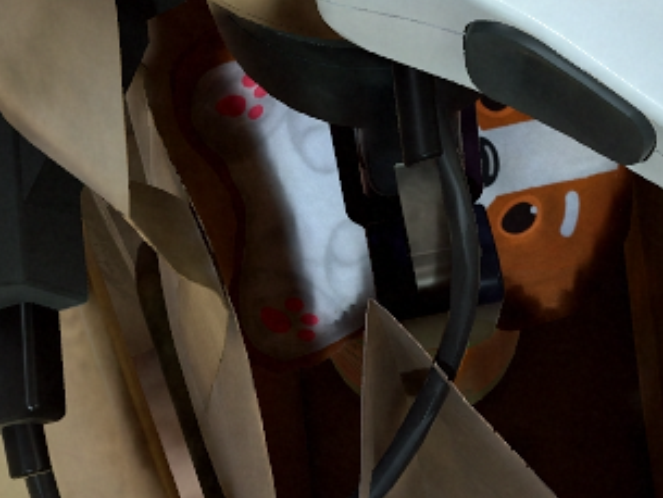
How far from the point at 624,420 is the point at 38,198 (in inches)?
16.58

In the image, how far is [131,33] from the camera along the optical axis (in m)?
0.215

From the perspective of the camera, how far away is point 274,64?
242 millimetres

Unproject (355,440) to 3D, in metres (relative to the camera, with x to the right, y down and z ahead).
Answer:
(0.011, 0.089, 0.581)

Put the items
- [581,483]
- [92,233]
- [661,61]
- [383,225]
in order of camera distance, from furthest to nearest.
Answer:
[92,233], [581,483], [383,225], [661,61]

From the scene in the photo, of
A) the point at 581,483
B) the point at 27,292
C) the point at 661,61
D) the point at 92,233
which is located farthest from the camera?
the point at 92,233

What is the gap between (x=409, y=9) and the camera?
18.3 cm

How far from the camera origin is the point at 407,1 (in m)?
0.181

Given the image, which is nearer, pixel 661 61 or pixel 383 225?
pixel 661 61

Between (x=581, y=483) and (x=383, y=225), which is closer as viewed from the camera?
(x=383, y=225)

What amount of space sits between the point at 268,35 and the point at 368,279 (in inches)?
5.52

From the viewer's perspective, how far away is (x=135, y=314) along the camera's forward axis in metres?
0.980

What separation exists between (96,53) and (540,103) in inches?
2.64

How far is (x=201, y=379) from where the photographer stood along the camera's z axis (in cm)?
28.2

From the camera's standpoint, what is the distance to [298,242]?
1.184 ft

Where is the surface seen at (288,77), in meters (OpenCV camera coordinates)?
(-0.008, -0.033, 0.244)

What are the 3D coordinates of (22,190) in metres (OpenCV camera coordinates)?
(-0.050, -0.009, 0.202)

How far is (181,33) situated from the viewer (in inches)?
18.09

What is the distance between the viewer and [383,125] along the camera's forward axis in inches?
10.07

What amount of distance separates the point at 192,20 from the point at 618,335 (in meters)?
0.252

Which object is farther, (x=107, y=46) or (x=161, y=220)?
(x=161, y=220)

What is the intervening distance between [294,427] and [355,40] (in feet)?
1.271

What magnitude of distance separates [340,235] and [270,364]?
0.052m
